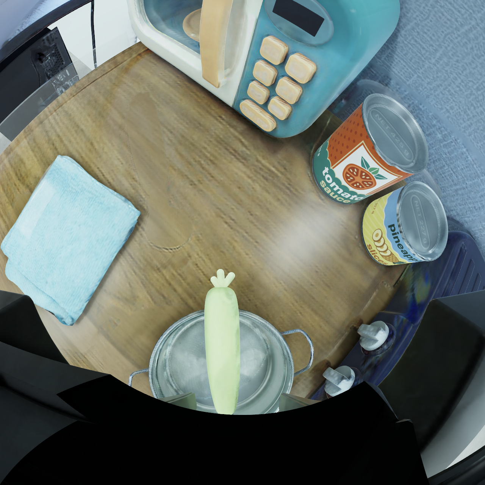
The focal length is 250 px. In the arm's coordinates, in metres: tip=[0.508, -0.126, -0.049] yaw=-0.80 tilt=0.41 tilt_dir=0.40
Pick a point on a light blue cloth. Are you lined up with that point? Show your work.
Light blue cloth: pixel (65, 233)
Where the gripper would land: (231, 381)
Error right in the picture ≈ -0.132 m
Error up in the picture ≈ 0.098 m
Picture right, in the arm's axes = (cos(yaw), sin(yaw)) = (cos(-0.80), sin(-0.80)) = (0.697, -0.717)
Picture up, in the arm's axes = (-sin(yaw), cos(yaw)) = (0.717, 0.697)
Move = error right · picture right + error up · picture up = -0.132 · (0.697, -0.717) + 0.098 · (0.717, 0.697) = (-0.022, 0.163) m
New position = tip + move = (0.508, -0.126) + (-0.022, 0.163) = (0.486, 0.037) m
Distance to move = √((-0.022)² + 0.163²) = 0.164 m
Lined up (within 0.02 m)? 0.164 ≥ 0.02, so no
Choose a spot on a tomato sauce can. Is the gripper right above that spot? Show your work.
Tomato sauce can: pixel (366, 143)
Where the gripper would land: (231, 381)
Error right in the picture ≈ 0.085 m
Error up in the picture ≈ 0.149 m
Picture right, in the arm's axes = (cos(yaw), sin(yaw)) = (cos(-0.80), sin(-0.80)) = (0.697, -0.717)
Picture up, in the arm's axes = (-sin(yaw), cos(yaw)) = (0.717, 0.697)
Move = error right · picture right + error up · picture up = 0.085 · (0.697, -0.717) + 0.149 · (0.717, 0.697) = (0.166, 0.043) m
New position = tip + move = (0.508, -0.126) + (0.166, 0.043) = (0.674, -0.083) m
Distance to move = √(0.166² + 0.043²) = 0.171 m
Lined up (within 0.02 m)? 0.171 ≥ 0.02, so no
